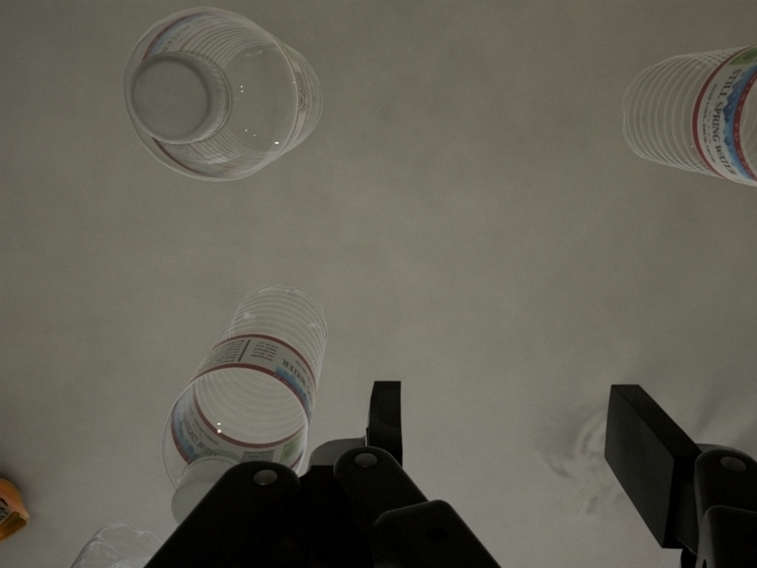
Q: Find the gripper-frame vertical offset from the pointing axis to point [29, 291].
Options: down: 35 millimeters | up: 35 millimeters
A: down: 35 millimeters
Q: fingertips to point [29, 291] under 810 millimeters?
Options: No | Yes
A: Yes
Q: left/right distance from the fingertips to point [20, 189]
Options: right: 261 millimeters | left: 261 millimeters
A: left: 261 millimeters
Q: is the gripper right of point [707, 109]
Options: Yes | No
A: No
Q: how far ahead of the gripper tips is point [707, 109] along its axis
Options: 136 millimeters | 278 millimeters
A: 136 millimeters
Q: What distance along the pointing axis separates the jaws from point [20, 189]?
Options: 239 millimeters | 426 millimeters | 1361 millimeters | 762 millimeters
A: 239 millimeters
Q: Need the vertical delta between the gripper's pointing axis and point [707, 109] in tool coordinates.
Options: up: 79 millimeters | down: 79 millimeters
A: up: 79 millimeters
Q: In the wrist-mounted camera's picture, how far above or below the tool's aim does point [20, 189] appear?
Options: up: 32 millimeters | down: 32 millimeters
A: up: 32 millimeters
